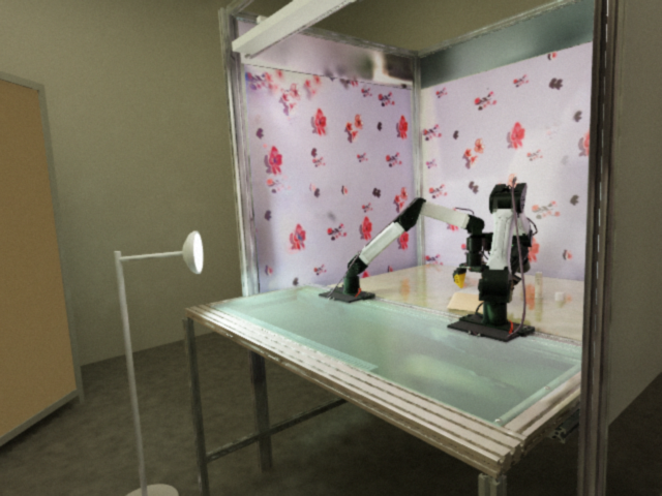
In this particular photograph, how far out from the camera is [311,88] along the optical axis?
6.294 feet

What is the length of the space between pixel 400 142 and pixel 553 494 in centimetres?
169.5

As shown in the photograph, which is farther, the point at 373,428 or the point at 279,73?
the point at 373,428

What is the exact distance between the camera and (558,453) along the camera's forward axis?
1894mm

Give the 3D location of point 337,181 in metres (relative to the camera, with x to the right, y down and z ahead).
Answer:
(0.032, -0.314, 2.034)

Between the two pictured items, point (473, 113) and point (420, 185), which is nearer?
point (473, 113)

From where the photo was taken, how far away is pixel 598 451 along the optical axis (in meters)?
0.775

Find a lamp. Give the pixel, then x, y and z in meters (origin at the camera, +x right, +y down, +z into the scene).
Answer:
(194, 266), at (-0.462, 0.062, 1.470)

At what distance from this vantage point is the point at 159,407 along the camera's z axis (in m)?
2.511

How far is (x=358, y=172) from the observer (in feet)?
6.924

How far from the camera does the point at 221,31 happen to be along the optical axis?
166.4 cm

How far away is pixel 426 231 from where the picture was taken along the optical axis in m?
2.370

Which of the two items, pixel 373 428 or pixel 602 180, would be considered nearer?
pixel 602 180

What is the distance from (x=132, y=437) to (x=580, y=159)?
2.449 m

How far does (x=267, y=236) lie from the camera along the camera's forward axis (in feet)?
5.965

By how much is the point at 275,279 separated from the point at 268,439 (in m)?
0.701

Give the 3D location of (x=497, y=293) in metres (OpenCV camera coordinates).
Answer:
(0.461, 0.128, 1.200)

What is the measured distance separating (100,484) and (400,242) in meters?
1.773
